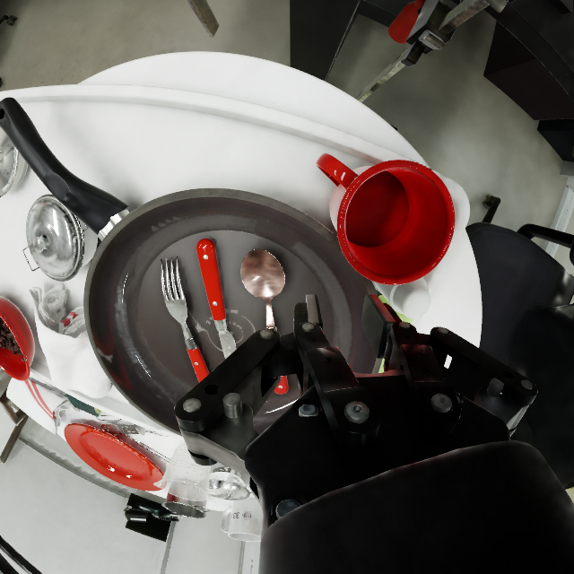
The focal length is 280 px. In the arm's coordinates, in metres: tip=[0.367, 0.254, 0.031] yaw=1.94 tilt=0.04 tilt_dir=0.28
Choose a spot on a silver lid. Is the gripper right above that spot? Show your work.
Silver lid: at (49, 252)
Where the gripper would land: (322, 257)
Gap right in the image ≈ -0.283 m
Gap up in the image ≈ 0.022 m
Image right, in the arm's axes = (cos(yaw), sin(yaw)) = (cos(1.94), sin(1.94)) = (-0.361, 0.933)
Image up, in the arm's axes = (-sin(yaw), cos(yaw)) = (-0.933, -0.361)
Move = gap right × image right + gap up × image up = -0.283 × (-0.361, 0.933) + 0.022 × (-0.933, -0.361) = (0.082, -0.272) m
Target = tip + move = (0.367, 0.254) + (0.082, -0.272) = (0.449, -0.018) m
Length of the move = √(0.082² + (-0.272)²) = 0.284 m
Lined up (within 0.02 m)? 0.284 ≥ 0.02, so no
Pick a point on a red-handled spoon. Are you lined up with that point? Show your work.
Red-handled spoon: at (267, 269)
Where the gripper would land: (322, 257)
Gap right in the image ≈ -0.051 m
Gap up in the image ≈ -0.012 m
Image right, in the arm's axes = (cos(yaw), sin(yaw)) = (cos(1.94), sin(1.94)) = (-0.361, 0.933)
Image up, in the arm's axes = (-sin(yaw), cos(yaw)) = (-0.933, -0.361)
Move = gap right × image right + gap up × image up = -0.051 × (-0.361, 0.933) + (-0.012) × (-0.933, -0.361) = (0.030, -0.043) m
Target = tip + move = (0.367, 0.254) + (0.030, -0.043) = (0.397, 0.211) m
Length of the move = √(0.030² + (-0.043)²) = 0.052 m
Lined up (within 0.02 m)? 0.052 ≥ 0.02, so no
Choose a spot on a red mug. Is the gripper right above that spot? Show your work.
Red mug: at (404, 246)
Where the gripper would land: (322, 257)
Gap right in the image ≈ 0.074 m
Gap up in the image ≈ 0.019 m
Image right, in the arm's axes = (cos(yaw), sin(yaw)) = (cos(1.94), sin(1.94)) = (-0.361, 0.933)
Image up, in the arm's axes = (-sin(yaw), cos(yaw)) = (-0.933, -0.361)
Move = gap right × image right + gap up × image up = 0.074 × (-0.361, 0.933) + 0.019 × (-0.933, -0.361) = (-0.044, 0.062) m
Target = tip + move = (0.367, 0.254) + (-0.044, 0.062) = (0.323, 0.316) m
Length of the move = √((-0.044)² + 0.062²) = 0.076 m
Lined up (within 0.02 m)? 0.076 ≥ 0.02, so no
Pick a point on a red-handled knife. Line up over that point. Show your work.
Red-handled knife: at (204, 256)
Where the gripper would land: (322, 257)
Gap right in the image ≈ -0.111 m
Gap up in the image ≈ 0.002 m
Image right, in the arm's axes = (cos(yaw), sin(yaw)) = (cos(1.94), sin(1.94)) = (-0.361, 0.933)
Image up, in the arm's axes = (-sin(yaw), cos(yaw)) = (-0.933, -0.361)
Move = gap right × image right + gap up × image up = -0.111 × (-0.361, 0.933) + 0.002 × (-0.933, -0.361) = (0.038, -0.104) m
Target = tip + move = (0.367, 0.254) + (0.038, -0.104) = (0.405, 0.150) m
Length of the move = √(0.038² + (-0.104)²) = 0.111 m
Lined up before moving (within 0.02 m)? 0.111 ≥ 0.02, so no
